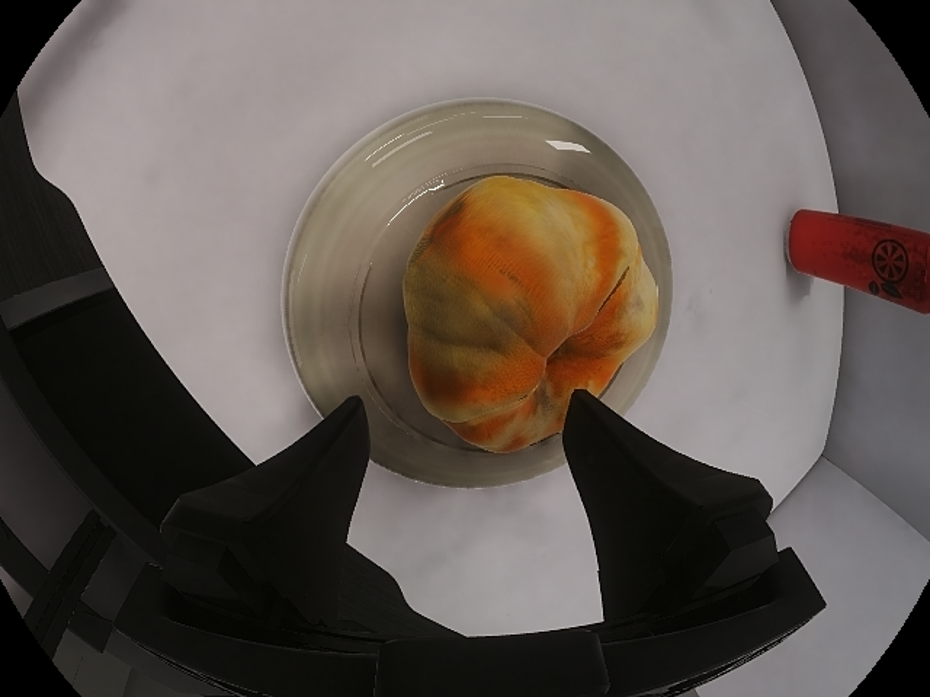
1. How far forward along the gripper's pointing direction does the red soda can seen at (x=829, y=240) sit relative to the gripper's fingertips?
roughly 3.1in
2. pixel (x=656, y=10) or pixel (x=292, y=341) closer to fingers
pixel (x=292, y=341)
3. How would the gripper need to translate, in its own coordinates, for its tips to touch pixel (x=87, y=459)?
left by 12.3in, then down by 3.3in, then forward by 0.8in
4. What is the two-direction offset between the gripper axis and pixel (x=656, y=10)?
right by 4.9in, then up by 8.3in
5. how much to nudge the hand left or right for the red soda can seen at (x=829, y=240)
right by 10.8in
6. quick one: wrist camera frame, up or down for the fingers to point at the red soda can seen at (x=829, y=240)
up
